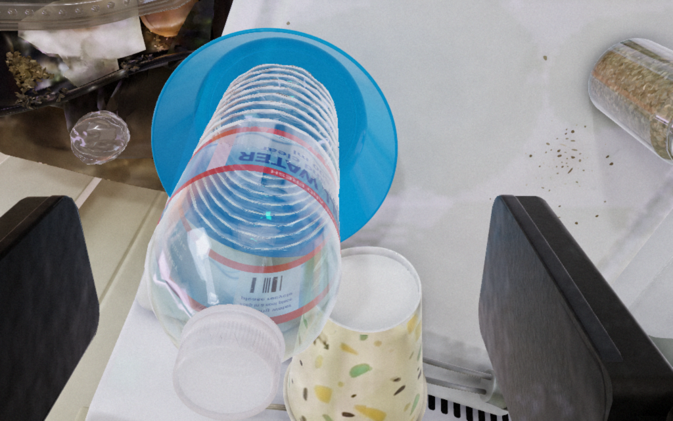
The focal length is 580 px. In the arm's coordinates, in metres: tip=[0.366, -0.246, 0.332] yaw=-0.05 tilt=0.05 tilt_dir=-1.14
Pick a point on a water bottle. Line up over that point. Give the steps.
Water bottle: at (235, 194)
Spot straight below the gripper: above the picture
Offset right in the picture ~ -0.020 m
Offset up in the picture ~ -0.033 m
Picture right, in the arm's axes = (cos(yaw), sin(yaw)) = (cos(-0.05), sin(-0.05)) = (0.999, -0.050)
Picture up, in the arm's axes = (-sin(yaw), cos(yaw)) = (0.050, 0.999)
Move = offset right * picture right + offset up * picture up = -0.020 * (0.999, -0.050) + (-0.033) * (0.050, 0.999) = (-0.022, -0.032) m
New position = tip + move = (0.366, -0.246) + (-0.022, -0.032) = (0.344, -0.278) m
Length of the move = sqrt((-0.022)**2 + (-0.032)**2) = 0.039 m
Lined up before moving (within 0.02 m)? 0.039 >= 0.02, so no
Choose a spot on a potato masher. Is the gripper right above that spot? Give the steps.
Potato masher: at (488, 379)
Spot straight below the gripper: above the picture
Offset right in the picture ~ 0.116 m
Offset up in the picture ~ -0.245 m
Picture right, in the arm's axes = (cos(yaw), sin(yaw)) = (cos(-0.05), sin(-0.05)) = (0.999, -0.050)
Picture up, in the arm's axes = (-sin(yaw), cos(yaw)) = (0.050, 0.999)
Move = offset right * picture right + offset up * picture up = 0.116 * (0.999, -0.050) + (-0.245) * (0.050, 0.999) = (0.104, -0.251) m
New position = tip + move = (0.366, -0.246) + (0.104, -0.251) = (0.470, -0.497) m
Length of the move = sqrt(0.104**2 + (-0.251)**2) = 0.272 m
Lined up (within 0.02 m)? 0.272 >= 0.02, so no
